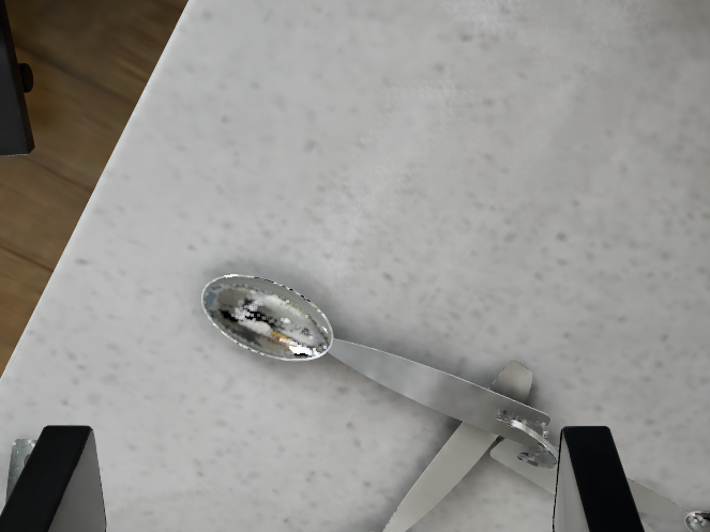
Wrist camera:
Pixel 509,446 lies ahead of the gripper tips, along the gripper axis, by 18.6 cm.
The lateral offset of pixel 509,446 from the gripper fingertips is 5.8 cm right.
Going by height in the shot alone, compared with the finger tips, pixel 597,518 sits lower.
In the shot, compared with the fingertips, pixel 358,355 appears higher.
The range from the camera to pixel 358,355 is 37.6 cm.
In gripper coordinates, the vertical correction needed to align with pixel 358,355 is 10.0 cm down.
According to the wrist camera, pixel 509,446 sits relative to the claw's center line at 14.3 cm down.
